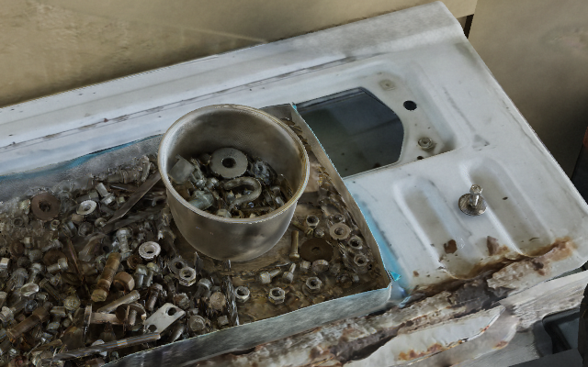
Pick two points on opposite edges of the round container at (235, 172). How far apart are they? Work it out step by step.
Physical size ≈ 14.6 cm
Edges: (215, 104), (260, 254)
Size in pixels = √((260 − 215)² + (254 − 104)²) = 157 px
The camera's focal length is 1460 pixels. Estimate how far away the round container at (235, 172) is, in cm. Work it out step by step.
Depth = focal length × physical size ÷ size in pixels = 1460 × 14.6 ÷ 157 = 135.8 cm
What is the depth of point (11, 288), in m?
1.334
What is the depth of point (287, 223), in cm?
134.3
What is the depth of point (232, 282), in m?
1.366
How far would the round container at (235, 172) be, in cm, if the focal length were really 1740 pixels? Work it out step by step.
Depth = focal length × physical size ÷ size in pixels = 1740 × 14.6 ÷ 157 = 161.8 cm
